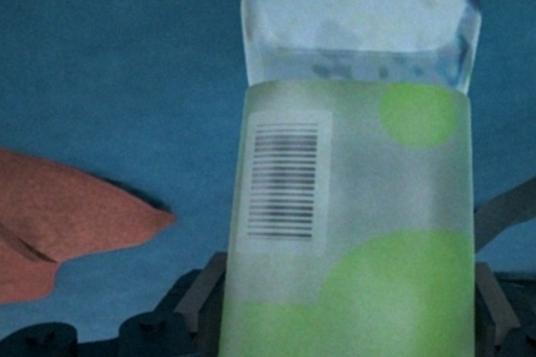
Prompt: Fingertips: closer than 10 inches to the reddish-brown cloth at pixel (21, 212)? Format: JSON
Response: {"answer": true}

